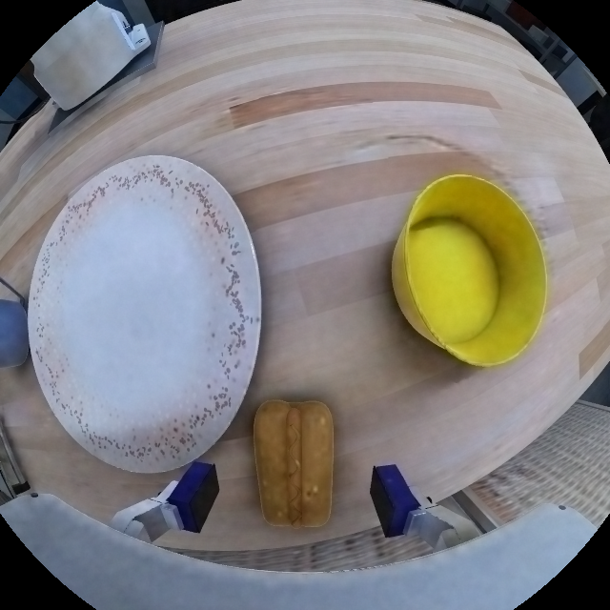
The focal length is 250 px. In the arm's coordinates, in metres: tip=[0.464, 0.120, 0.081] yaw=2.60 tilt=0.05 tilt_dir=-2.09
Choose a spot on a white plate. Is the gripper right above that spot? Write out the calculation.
White plate: at (162, 241)
Where the gripper would land: (295, 456)
Offset right in the image ≈ -0.102 m
Offset up in the image ≈ 0.142 m
Image right, in the arm's axes = (cos(yaw), sin(yaw)) = (cos(2.60), sin(2.60)) = (-0.857, 0.516)
Image up, in the arm's axes = (-sin(yaw), cos(yaw)) = (-0.516, -0.857)
Move = offset right * image right + offset up * image up = -0.102 * (-0.857, 0.516) + 0.142 * (-0.516, -0.857) = (0.014, -0.174) m
Target = tip + move = (0.464, 0.120) + (0.014, -0.174) = (0.478, -0.054) m
Distance to move = sqrt(0.014^2 + (-0.174)^2) = 0.175 m
Lined up (within 0.02 m)? 0.175 >= 0.02, so no
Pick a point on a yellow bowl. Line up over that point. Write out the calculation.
Yellow bowl: at (460, 244)
Where the gripper would land: (295, 456)
Offset right in the image ≈ 0.126 m
Offset up in the image ≈ 0.140 m
Image right, in the arm's axes = (cos(yaw), sin(yaw)) = (cos(2.60), sin(2.60)) = (-0.857, 0.516)
Image up, in the arm's axes = (-sin(yaw), cos(yaw)) = (-0.516, -0.857)
Move = offset right * image right + offset up * image up = 0.126 * (-0.857, 0.516) + 0.140 * (-0.516, -0.857) = (-0.180, -0.055) m
Target = tip + move = (0.464, 0.120) + (-0.180, -0.055) = (0.284, 0.065) m
Distance to move = sqrt((-0.180)^2 + (-0.055)^2) = 0.188 m
Lined up already (within 0.02 m)? 0.188 >= 0.02, so no
